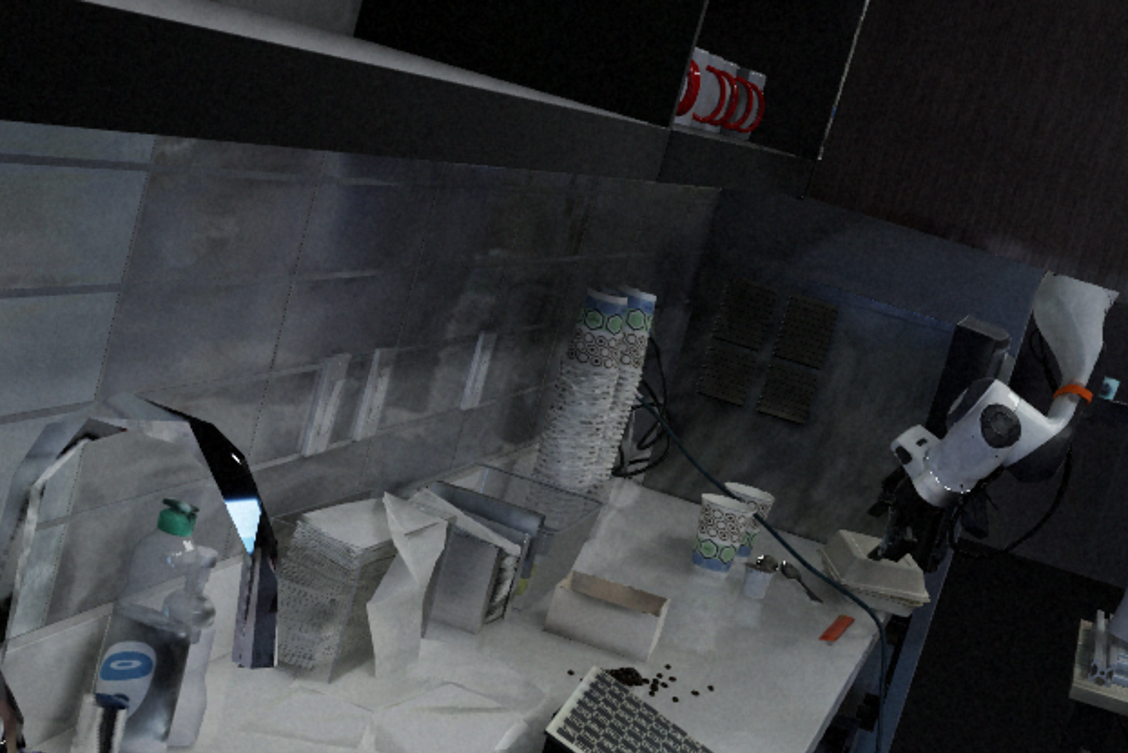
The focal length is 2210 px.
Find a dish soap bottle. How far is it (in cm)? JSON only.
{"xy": [145, 608], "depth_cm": 196.4}
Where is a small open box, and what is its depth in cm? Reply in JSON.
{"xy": [602, 601], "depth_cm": 281.2}
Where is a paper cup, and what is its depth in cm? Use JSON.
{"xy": [715, 539], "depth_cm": 343.3}
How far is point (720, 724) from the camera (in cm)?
263.4
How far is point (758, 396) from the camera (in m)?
3.996
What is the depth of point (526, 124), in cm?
161.3
